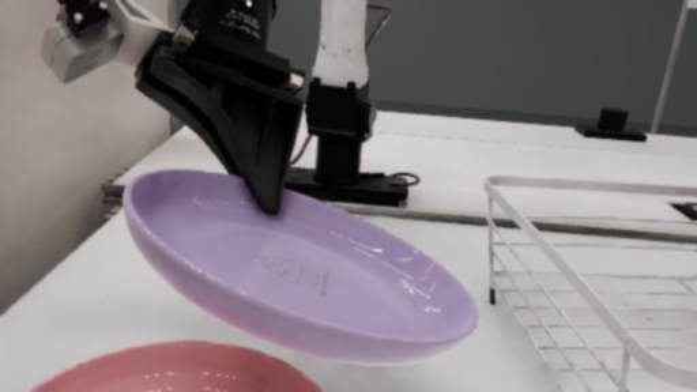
1. Next: the purple plate located at (366,287) or the white wire dish rack located at (670,373), which is closer to the camera?
white wire dish rack
2. which one is more distant the surface at (49,161) or the surface at (180,245)
surface at (49,161)
3. In this image, which is closer: the surface at (492,140) or the surface at (341,33)?
surface at (341,33)
4. depth from camera for the surface at (513,374)
Answer in inches. No need to be exact.
18
5. how about the surface at (105,350), is it farther than 10 inches from the camera
(Y/N)
Y
6. Check: the surface at (42,345) nearer than 10 inches to camera? (Y/N)
N
